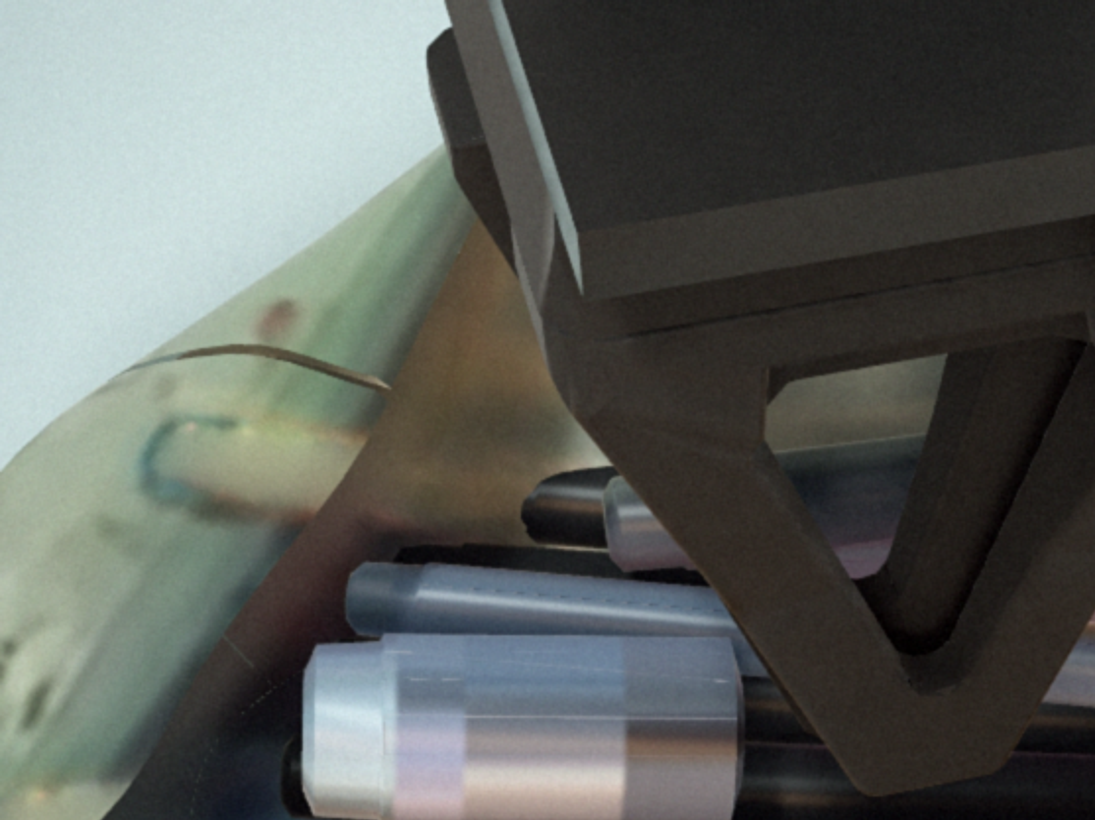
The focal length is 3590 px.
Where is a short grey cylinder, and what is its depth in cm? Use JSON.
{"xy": [632, 702], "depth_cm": 35.7}
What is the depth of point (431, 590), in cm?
37.5
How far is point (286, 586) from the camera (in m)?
0.389
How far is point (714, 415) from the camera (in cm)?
28.8
